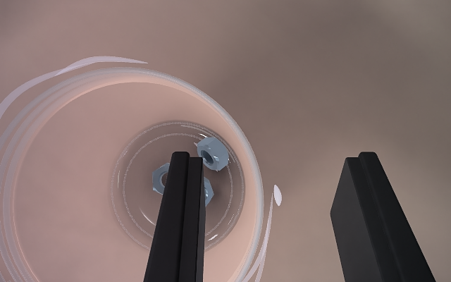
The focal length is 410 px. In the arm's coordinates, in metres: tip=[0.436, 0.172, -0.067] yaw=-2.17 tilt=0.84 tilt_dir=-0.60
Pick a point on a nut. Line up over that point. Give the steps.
Nut: pixel (208, 150)
Where the gripper would land: (261, 183)
Error right in the image ≈ -0.021 m
Error up in the image ≈ 0.016 m
Image right, in the arm's axes = (cos(yaw), sin(yaw)) = (cos(-2.17), sin(-2.17)) = (-0.564, -0.826)
Image up, in the arm's axes = (-sin(yaw), cos(yaw)) = (0.826, -0.564)
Move = error right · image right + error up · image up = -0.021 · (-0.564, -0.826) + 0.016 · (0.826, -0.564) = (0.025, 0.008) m
New position = tip + move = (0.436, 0.172) + (0.025, 0.008) = (0.461, 0.180) m
Length of the move = √(0.025² + 0.008²) = 0.026 m
Lined up before the move (within 0.02 m)? 0.026 ≥ 0.02, so no
